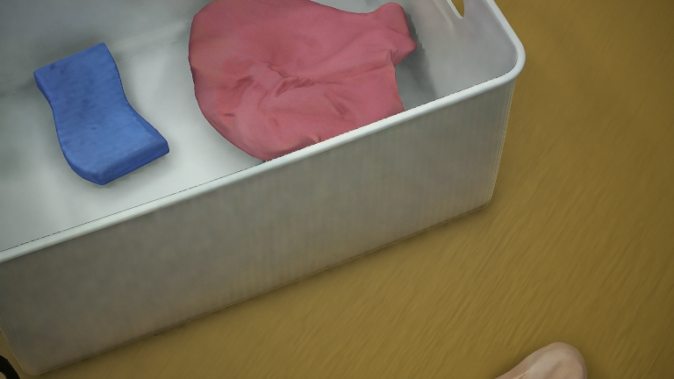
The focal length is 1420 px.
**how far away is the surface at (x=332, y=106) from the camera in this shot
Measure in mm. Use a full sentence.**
The depth of the surface at (x=332, y=106) is 1013 millimetres.

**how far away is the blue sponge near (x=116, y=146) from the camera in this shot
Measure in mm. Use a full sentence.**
The depth of the blue sponge near (x=116, y=146) is 1048 millimetres.

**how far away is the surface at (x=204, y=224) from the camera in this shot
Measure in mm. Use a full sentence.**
The depth of the surface at (x=204, y=224) is 895 millimetres.

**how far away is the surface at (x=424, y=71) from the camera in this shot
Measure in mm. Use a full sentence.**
The depth of the surface at (x=424, y=71) is 1094 millimetres.

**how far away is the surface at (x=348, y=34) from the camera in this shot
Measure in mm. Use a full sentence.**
The depth of the surface at (x=348, y=34) is 1068 millimetres.

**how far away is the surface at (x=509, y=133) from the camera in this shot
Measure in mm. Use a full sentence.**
The depth of the surface at (x=509, y=133) is 1080 millimetres.

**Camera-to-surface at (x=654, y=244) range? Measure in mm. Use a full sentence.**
The surface at (x=654, y=244) lies at roughly 1021 millimetres from the camera.

